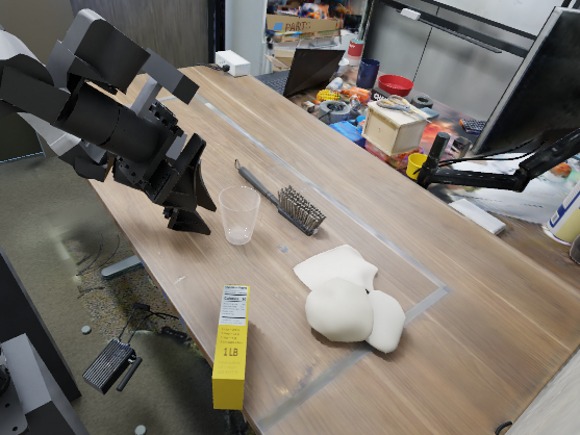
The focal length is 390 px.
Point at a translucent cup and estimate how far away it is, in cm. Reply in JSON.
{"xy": [238, 216], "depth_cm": 77.0}
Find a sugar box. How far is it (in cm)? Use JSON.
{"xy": [233, 342], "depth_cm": 56.4}
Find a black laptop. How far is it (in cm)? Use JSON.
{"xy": [298, 80], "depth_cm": 151.4}
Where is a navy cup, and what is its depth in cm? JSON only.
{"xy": [370, 67], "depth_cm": 165.9}
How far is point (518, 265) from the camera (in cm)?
88.8
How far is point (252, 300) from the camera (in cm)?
74.3
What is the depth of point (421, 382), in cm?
65.7
